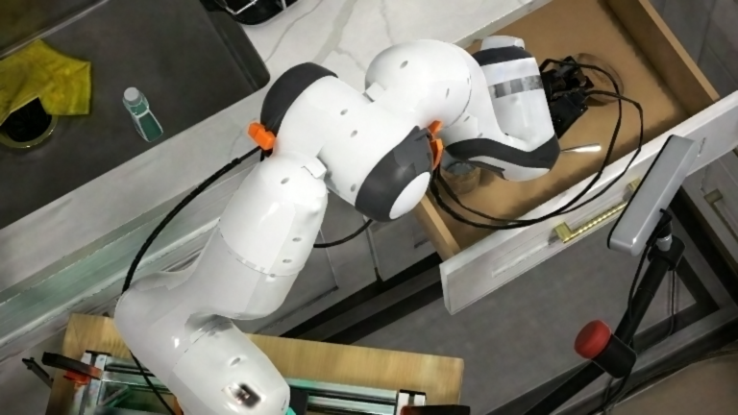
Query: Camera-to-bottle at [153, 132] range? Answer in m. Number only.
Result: 2.43
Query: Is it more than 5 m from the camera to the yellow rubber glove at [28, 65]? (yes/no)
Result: No
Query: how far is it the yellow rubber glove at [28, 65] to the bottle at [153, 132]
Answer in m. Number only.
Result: 0.25
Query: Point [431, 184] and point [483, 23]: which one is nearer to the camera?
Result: point [431, 184]
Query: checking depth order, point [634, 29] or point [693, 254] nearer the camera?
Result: point [634, 29]
